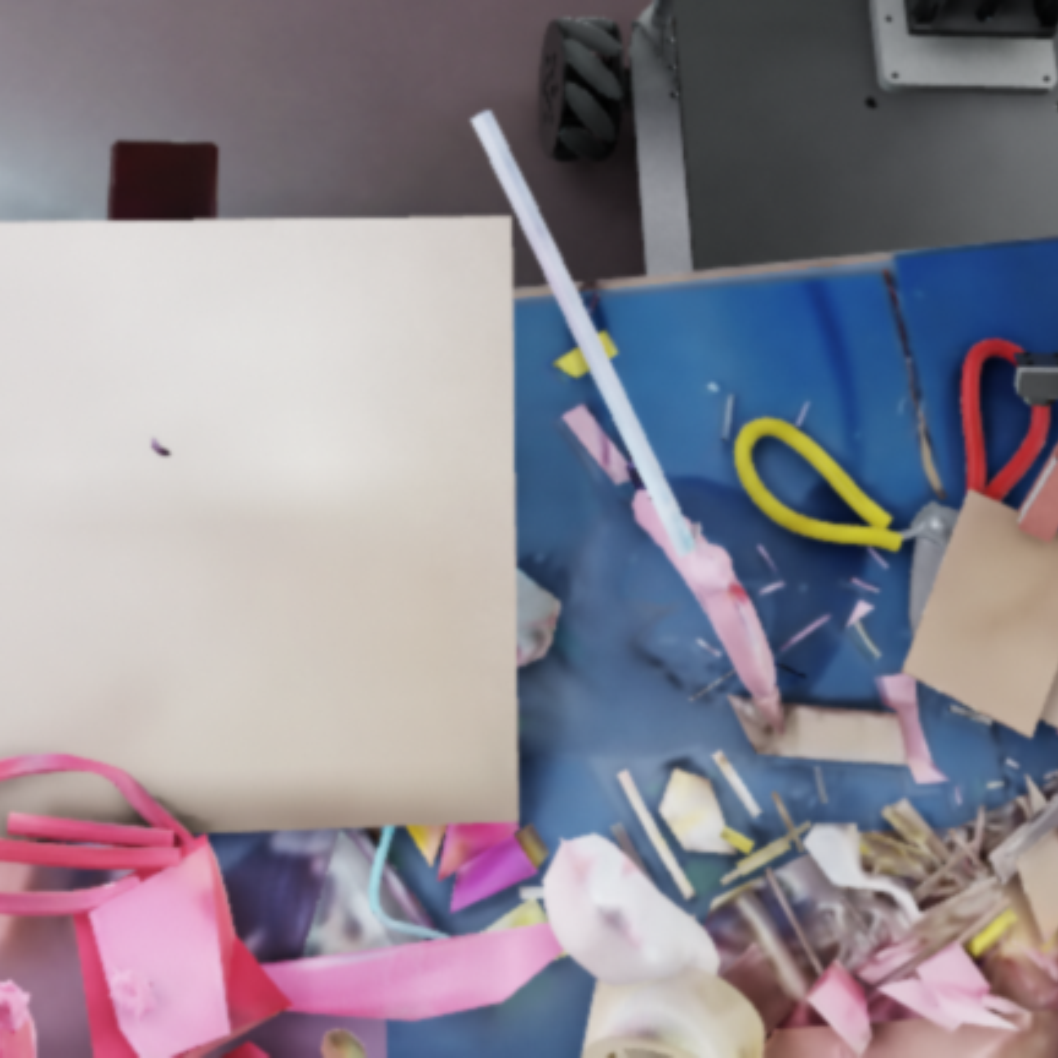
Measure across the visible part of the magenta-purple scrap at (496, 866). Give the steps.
Real size ≈ 4.2 cm
Edges: (453, 888), (523, 853)
Size in the image = sqrt((523 - 453)^2 + (888 - 853)^2) = 78 px
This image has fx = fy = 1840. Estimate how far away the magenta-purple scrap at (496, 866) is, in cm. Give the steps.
Distance from the camera = focal length * real size / size in the image = 1840 * 4.2 / 78 = 99.1 cm
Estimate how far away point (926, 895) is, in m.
0.989
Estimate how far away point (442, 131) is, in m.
2.027
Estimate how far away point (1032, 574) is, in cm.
102.2
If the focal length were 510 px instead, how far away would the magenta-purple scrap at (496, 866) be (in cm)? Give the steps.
Distance from the camera = focal length * real size / size in the image = 510 * 4.2 / 78 = 27.5 cm
